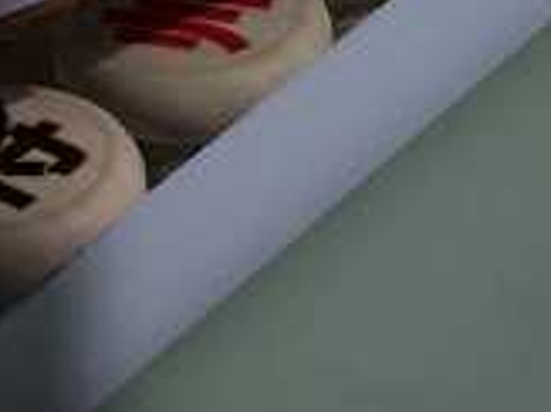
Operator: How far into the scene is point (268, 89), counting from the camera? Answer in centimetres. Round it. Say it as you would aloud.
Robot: thirty-four centimetres
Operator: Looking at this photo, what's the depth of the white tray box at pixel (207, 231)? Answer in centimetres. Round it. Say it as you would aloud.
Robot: thirty-three centimetres
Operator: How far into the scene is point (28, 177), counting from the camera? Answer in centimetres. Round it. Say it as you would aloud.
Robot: thirty-three centimetres
